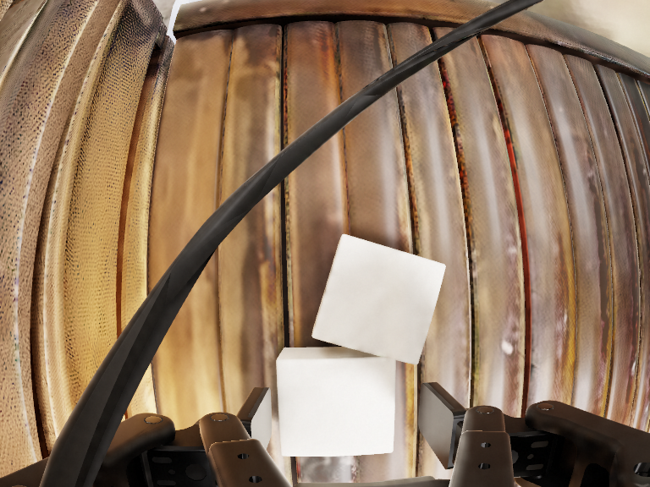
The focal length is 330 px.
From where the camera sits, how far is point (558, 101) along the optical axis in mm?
173

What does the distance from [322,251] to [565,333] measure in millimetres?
153

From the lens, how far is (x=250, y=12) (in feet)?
0.565

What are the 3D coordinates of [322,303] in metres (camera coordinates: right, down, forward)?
(-0.001, 0.024, 0.131)

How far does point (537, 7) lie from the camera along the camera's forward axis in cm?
20.2

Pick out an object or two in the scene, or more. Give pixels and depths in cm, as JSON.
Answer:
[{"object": "white block", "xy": [337, 394], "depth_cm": 12.7}]

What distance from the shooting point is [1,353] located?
0.077 meters

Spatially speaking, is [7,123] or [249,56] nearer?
[7,123]

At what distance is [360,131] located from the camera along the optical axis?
168 millimetres

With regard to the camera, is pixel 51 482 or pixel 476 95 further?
pixel 476 95

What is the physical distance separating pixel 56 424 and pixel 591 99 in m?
0.384

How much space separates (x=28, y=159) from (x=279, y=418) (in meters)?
0.155

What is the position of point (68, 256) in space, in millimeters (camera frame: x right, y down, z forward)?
(-116, 6, 118)

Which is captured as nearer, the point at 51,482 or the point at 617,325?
the point at 51,482

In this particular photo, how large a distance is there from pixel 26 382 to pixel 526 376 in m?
0.252

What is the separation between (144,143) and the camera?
0.198m

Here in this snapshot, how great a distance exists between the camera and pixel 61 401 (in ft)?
0.336

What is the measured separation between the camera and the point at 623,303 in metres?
0.157
